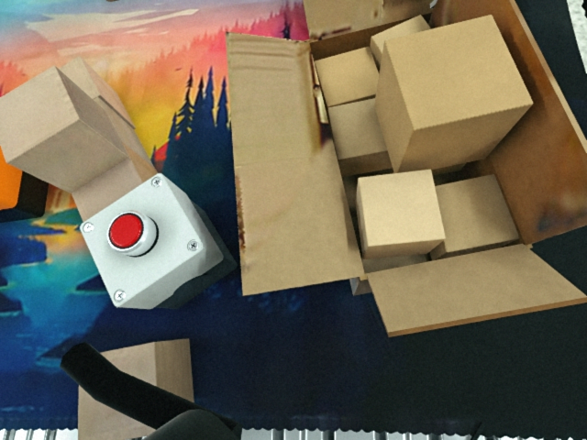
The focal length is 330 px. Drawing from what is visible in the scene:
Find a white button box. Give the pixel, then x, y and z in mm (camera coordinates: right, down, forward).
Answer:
(139, 236), at (-101, 11, 220)

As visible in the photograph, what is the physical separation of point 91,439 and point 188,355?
0.08 m

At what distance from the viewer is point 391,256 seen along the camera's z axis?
201 millimetres

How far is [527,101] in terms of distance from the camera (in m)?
0.14

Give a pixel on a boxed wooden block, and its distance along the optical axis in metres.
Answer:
[430, 98], 0.151 metres

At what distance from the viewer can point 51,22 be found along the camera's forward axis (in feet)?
1.44

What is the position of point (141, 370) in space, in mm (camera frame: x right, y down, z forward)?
(-107, 106, 235)

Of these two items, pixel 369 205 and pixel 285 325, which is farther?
pixel 285 325

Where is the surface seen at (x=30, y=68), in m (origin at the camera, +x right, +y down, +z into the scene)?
(-0.329, -0.190, 0.419)

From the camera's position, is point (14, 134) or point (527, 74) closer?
point (527, 74)

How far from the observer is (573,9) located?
339 mm

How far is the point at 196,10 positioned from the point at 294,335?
395 mm

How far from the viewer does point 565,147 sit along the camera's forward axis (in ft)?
0.48

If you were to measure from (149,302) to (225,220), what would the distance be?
10.5cm

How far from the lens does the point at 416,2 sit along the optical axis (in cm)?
22.2

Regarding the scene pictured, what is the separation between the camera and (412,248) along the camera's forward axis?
7.22 inches

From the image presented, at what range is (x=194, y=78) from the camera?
379 mm

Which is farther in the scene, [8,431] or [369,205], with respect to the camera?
[8,431]

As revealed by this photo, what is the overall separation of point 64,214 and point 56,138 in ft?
0.47
